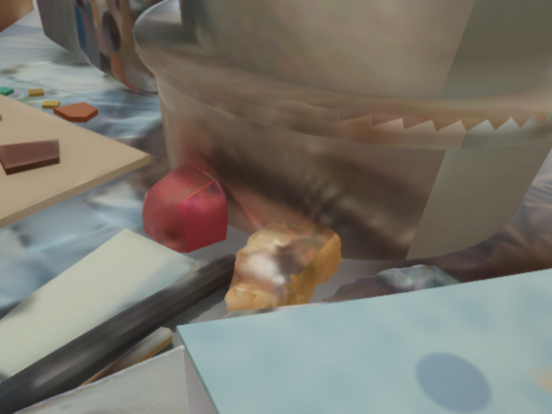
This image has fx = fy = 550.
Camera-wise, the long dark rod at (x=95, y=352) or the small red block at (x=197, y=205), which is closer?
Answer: long dark rod
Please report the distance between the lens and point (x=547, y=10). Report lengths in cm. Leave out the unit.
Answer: 22.4
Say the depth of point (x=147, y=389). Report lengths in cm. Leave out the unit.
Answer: 18.5
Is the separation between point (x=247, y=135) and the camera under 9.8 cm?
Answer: Nope
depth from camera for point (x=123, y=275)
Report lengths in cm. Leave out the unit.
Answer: 24.2
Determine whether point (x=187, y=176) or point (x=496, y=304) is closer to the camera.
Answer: point (x=496, y=304)
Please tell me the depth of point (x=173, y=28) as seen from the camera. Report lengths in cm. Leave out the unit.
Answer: 28.4
